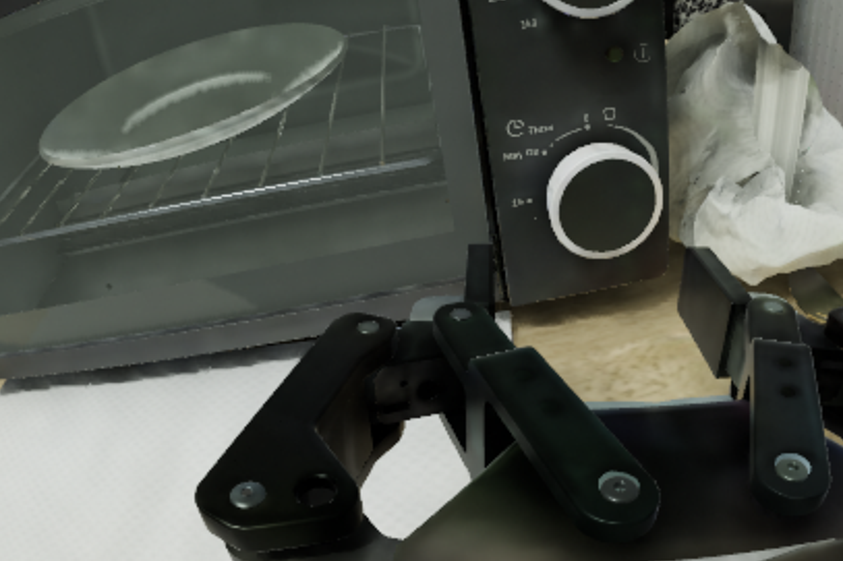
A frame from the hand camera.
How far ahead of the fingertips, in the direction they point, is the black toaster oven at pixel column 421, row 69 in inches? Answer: 1.9 inches
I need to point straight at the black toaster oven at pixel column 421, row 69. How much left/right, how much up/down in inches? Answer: left: 2.0 inches; up: 2.1 inches
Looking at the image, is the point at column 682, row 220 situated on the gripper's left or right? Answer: right
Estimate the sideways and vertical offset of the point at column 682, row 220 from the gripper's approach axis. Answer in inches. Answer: right: 2.6 inches; down: 0.9 inches
